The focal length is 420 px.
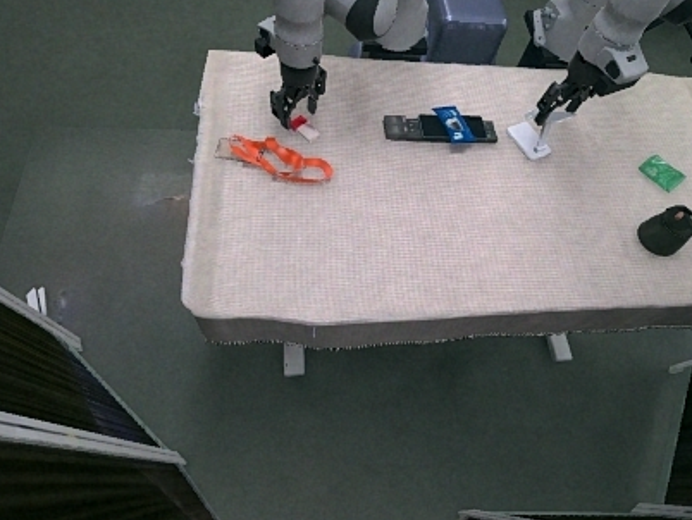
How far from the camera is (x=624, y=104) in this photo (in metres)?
1.137

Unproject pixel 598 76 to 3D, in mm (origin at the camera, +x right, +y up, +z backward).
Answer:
(480, 347, -803)

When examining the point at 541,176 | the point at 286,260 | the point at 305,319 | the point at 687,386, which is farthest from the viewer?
the point at 687,386

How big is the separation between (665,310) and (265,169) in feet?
2.959

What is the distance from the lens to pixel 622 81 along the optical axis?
75.0 centimetres

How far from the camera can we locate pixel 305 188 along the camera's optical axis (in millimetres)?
902

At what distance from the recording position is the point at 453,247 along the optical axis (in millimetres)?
866

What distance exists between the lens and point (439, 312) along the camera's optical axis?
0.792m

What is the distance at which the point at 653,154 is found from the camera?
1057mm

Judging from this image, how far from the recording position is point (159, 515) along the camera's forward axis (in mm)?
784

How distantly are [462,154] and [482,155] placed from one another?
5.1cm

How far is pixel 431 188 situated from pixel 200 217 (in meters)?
0.493

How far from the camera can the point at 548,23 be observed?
119.3 cm

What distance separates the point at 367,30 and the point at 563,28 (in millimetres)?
703

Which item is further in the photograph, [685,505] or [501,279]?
[685,505]

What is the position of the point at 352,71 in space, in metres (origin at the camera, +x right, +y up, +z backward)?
(0.016, 0.475, -1.090)

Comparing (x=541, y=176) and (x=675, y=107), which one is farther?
(x=675, y=107)
